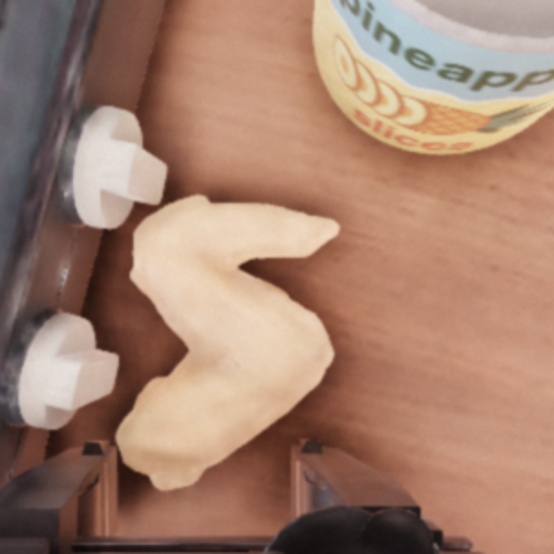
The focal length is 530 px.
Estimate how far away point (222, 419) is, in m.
0.12
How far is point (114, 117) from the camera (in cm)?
11.1
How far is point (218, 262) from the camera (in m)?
0.12
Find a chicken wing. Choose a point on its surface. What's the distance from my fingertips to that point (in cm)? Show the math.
Where the fingertips would meet: at (203, 491), depth ≈ 13.7 cm
Chicken wing: at (211, 395), depth ≈ 12.1 cm
Forward = object depth - fingertip depth = 12.1 - 13.7 = -1.6 cm
Right of the fingertips ≈ 0.2 cm
Down from the fingertips ≈ -2.7 cm
Distance = √(forward² + right² + down²) = √((-1.6)² + 0.2² + (-2.7)²) = 3.1 cm
